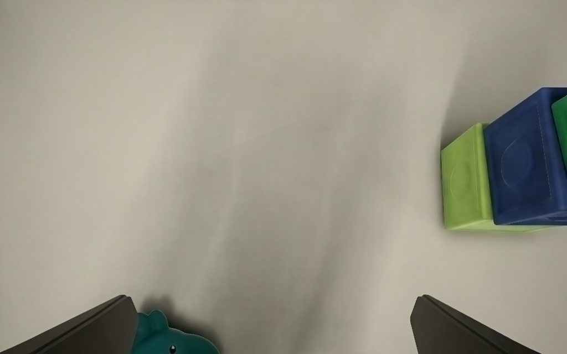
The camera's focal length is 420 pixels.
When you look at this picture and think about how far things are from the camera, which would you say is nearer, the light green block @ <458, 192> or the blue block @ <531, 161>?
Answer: the blue block
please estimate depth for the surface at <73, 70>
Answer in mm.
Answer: 295 millimetres
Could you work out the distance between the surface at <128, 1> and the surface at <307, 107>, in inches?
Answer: 6.1 inches
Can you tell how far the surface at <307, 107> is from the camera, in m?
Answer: 0.290 metres
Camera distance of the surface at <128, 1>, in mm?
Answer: 308 millimetres
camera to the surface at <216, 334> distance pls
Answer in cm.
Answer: 25.6 centimetres
